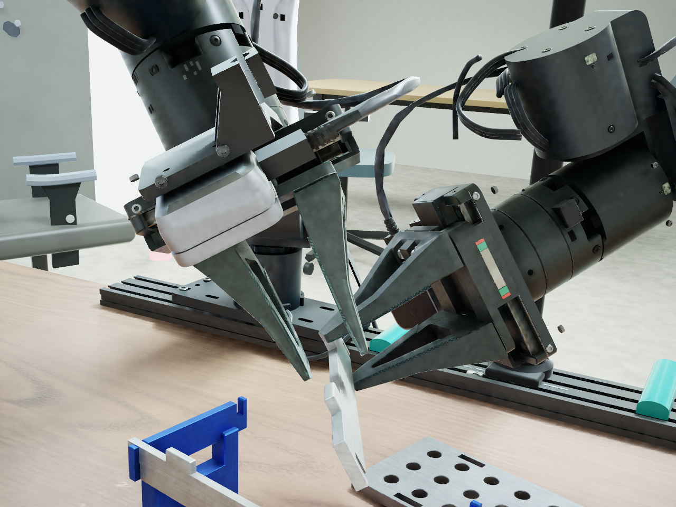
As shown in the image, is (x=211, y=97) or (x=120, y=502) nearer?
(x=211, y=97)

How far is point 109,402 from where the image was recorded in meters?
0.66

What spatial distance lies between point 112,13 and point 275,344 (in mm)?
510

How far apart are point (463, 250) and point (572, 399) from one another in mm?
295

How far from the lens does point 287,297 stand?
0.78 metres

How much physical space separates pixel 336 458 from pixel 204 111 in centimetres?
32.3

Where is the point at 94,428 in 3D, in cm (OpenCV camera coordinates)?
(-18.5, 13.3, 61.5)

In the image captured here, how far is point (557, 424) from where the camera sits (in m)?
0.65

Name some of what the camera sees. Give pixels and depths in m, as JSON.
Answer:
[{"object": "notched bar", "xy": [347, 443], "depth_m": 0.299}]

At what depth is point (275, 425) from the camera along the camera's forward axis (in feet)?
2.06

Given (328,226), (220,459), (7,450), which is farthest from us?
(7,450)

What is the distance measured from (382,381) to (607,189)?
0.16m

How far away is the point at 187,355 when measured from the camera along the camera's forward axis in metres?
0.76

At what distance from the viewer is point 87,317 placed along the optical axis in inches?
33.11

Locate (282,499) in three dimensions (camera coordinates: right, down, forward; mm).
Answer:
(-36, 162, 532)

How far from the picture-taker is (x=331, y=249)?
34.3cm

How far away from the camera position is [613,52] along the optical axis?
41.8cm

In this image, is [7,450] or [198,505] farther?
[7,450]
